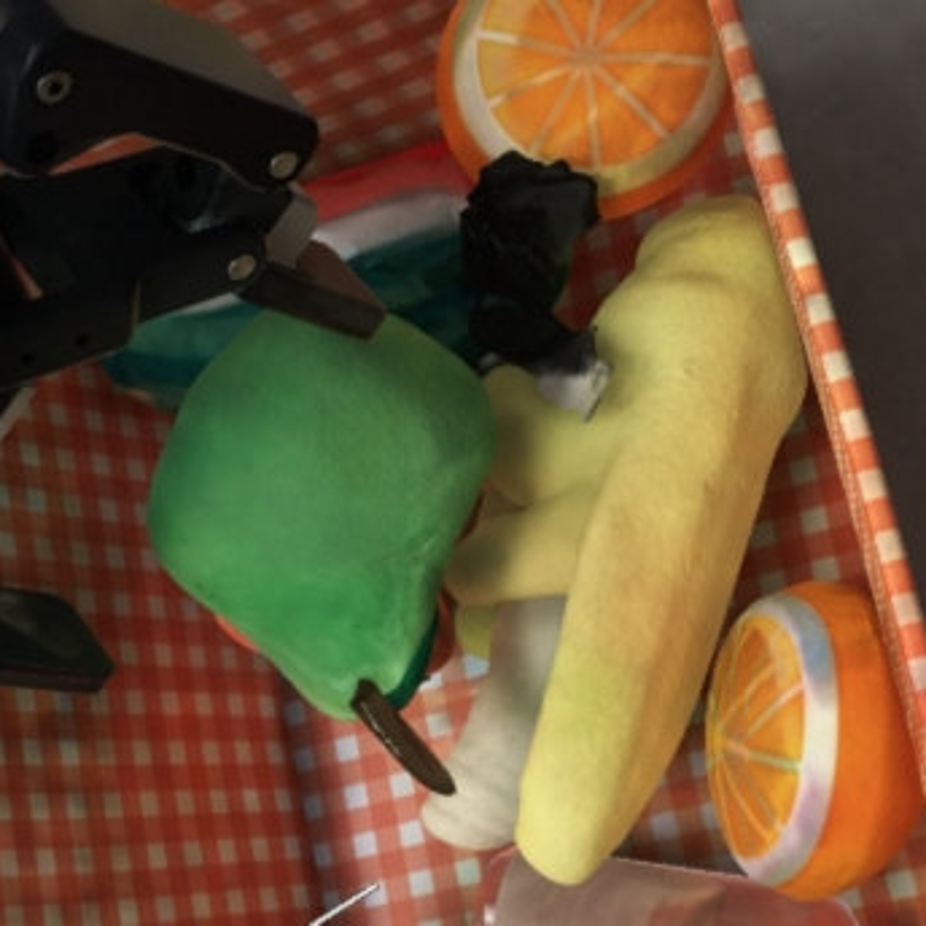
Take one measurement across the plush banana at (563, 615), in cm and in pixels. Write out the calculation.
Real span ≈ 13.6 cm
Opposite edges: (481, 850), (710, 197)
Span in the image = √((710 − 481)² + (850 − 197)²) = 692 px
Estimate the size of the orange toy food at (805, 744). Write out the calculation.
Real span ≈ 5.4 cm
Opposite edges: (768, 595), (842, 893)
Span in the image = √((842 − 768)² + (893 − 595)²) = 307 px
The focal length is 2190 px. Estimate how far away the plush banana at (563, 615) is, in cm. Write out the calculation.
Depth = focal length × real span / span in the image = 2190 × 13.6 / 692 = 43.0 cm
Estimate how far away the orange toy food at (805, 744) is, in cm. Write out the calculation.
Depth = focal length × real span / span in the image = 2190 × 5.4 / 307 = 38.5 cm
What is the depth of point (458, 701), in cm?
47.5
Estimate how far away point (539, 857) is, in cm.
40.7
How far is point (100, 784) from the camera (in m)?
0.43
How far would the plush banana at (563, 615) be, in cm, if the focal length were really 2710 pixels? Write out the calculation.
Depth = focal length × real span / span in the image = 2710 × 13.6 / 692 = 53.3 cm
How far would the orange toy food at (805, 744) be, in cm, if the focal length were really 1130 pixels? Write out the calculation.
Depth = focal length × real span / span in the image = 1130 × 5.4 / 307 = 19.9 cm
